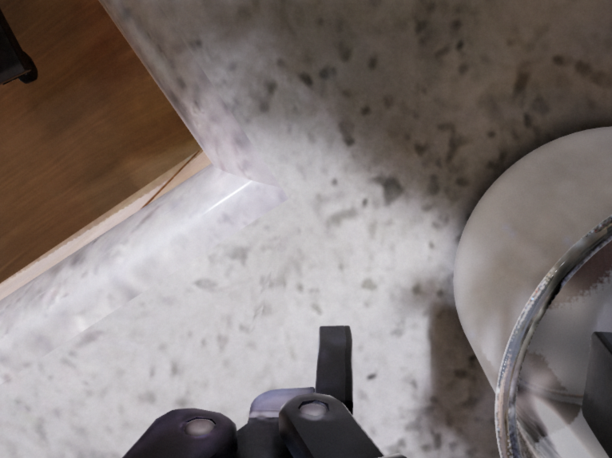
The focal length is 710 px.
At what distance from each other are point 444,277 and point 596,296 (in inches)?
1.90

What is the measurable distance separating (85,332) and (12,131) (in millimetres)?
961

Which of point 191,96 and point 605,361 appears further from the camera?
point 191,96

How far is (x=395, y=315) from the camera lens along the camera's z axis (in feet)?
0.748

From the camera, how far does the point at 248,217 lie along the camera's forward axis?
8.65 inches

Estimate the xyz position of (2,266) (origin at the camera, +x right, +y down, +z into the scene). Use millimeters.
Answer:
(-498, 62, 1158)

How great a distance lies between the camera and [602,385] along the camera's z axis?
0.152m

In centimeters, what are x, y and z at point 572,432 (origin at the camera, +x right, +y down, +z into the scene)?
(8.0, 6.1, 21.3)

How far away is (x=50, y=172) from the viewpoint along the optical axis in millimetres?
1111

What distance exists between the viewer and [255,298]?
0.227m

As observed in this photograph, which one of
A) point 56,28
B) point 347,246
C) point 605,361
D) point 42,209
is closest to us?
point 605,361

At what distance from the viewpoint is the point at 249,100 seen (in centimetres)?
20.9

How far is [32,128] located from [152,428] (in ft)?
3.523

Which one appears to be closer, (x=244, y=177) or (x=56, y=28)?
(x=244, y=177)

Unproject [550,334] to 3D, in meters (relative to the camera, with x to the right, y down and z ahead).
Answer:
(0.079, 0.034, 0.227)

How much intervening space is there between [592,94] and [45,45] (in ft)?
3.282

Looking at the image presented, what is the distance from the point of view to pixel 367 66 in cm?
20.6

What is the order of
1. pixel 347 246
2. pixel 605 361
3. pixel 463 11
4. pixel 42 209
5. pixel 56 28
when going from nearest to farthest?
pixel 605 361, pixel 463 11, pixel 347 246, pixel 56 28, pixel 42 209

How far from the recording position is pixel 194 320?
23.0 centimetres

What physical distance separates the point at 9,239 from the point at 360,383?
1038 millimetres

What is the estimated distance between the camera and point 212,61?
206mm

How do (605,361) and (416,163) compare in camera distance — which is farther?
(416,163)

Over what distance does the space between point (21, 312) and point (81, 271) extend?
1.00 inches
